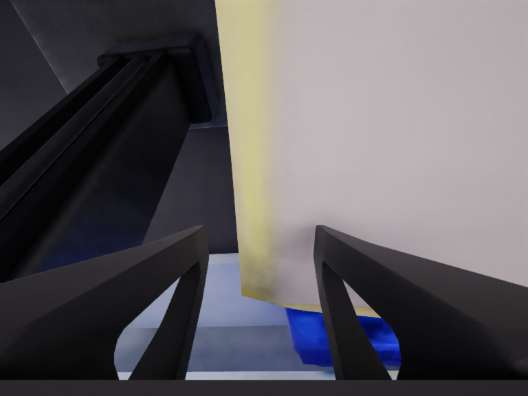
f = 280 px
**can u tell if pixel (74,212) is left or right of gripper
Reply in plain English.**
Pixel (74,212) is positioned to the gripper's left.

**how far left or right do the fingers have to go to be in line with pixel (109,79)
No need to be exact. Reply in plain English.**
The off-center distance of pixel (109,79) from the gripper centerline is 21 centimetres left.

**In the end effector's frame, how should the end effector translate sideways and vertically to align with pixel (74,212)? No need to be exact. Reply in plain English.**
The in-plane displacement from the gripper axis to pixel (74,212) amounts to 14 centimetres left and 4 centimetres down.

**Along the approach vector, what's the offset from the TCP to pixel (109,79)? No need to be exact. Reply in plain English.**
Along the gripper's pointing direction, pixel (109,79) lies ahead of the fingertips by 33 centimetres.

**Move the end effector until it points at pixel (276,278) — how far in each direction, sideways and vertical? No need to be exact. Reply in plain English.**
For a straight-on approach to pixel (276,278), shift the end effector 1 centimetre right and 3 centimetres down.

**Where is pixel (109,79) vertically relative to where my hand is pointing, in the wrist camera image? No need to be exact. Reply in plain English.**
According to the wrist camera, pixel (109,79) sits relative to the claw's center line at 5 centimetres up.

